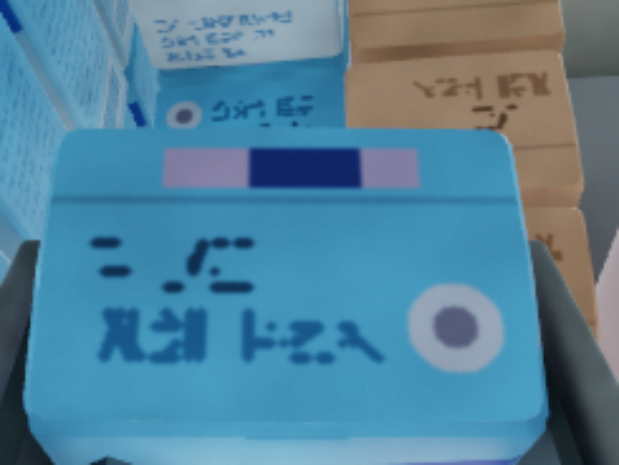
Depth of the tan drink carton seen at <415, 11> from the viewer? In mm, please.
around 235mm

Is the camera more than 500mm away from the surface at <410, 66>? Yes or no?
no

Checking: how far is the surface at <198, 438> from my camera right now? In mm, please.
around 94mm

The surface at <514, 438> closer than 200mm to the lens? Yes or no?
yes

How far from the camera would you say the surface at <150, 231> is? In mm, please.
around 101mm

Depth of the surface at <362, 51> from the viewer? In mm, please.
around 232mm

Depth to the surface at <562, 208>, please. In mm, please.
around 207mm

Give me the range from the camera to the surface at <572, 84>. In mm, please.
around 349mm

